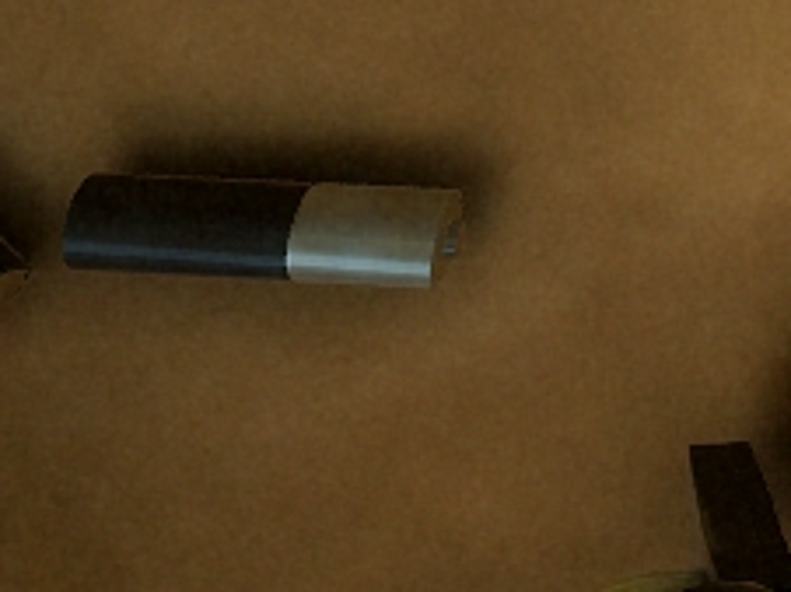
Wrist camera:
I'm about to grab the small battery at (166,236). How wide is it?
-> 1.1 cm
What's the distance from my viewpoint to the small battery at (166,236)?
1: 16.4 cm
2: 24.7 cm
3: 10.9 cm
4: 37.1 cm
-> 1: 16.4 cm
